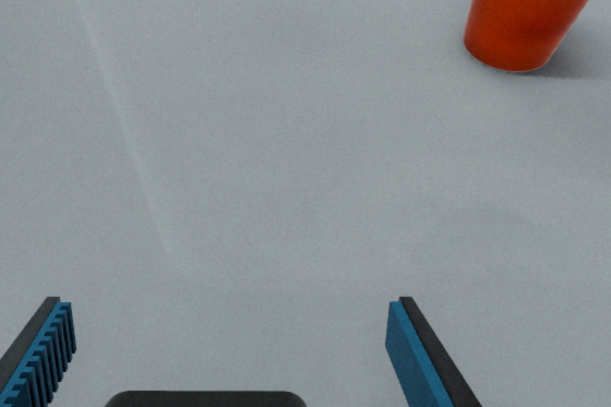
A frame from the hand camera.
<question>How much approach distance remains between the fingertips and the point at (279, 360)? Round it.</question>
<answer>About 4 centimetres</answer>
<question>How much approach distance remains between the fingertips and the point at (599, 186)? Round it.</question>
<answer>About 12 centimetres</answer>
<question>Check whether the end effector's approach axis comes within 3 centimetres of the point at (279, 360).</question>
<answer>No</answer>
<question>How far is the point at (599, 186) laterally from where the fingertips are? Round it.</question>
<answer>18 centimetres right</answer>
